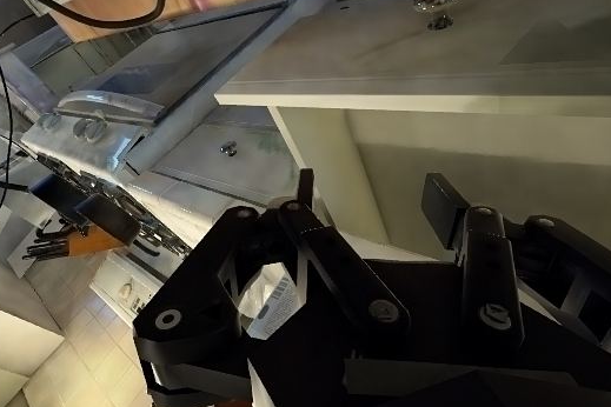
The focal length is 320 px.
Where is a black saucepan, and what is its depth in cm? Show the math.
Location: (66, 201)
Edges: (47, 204), (62, 177)
Span in the image = √((62 − 47)² + (204 − 177)²) = 31 px
True span ≈ 9.1 cm
Depth = focal length × true span ÷ span in the image = 320 × 9.1 ÷ 31 = 93.9 cm
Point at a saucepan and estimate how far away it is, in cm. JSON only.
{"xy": [120, 227], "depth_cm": 72.0}
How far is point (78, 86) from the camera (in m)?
1.65
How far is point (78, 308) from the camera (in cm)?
136.3
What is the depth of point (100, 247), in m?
1.42
